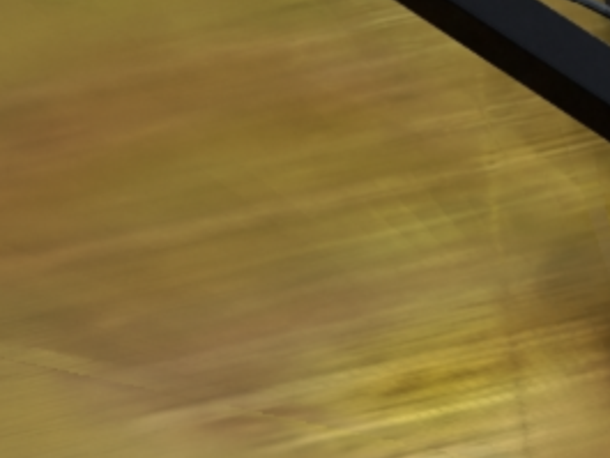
Looking at this photo, what's the depth of the spot at pixel (321, 40), in meters?
2.25m
If I drew a straight line from the spot at pixel (394, 47) to the spot at pixel (321, 40), how long would it be, in meters?
0.04m
How far is the spot at pixel (111, 383) from where the picture was taken, in meters?
2.10m
Find the depth of the spot at pixel (394, 47). In meters, please.
2.24m
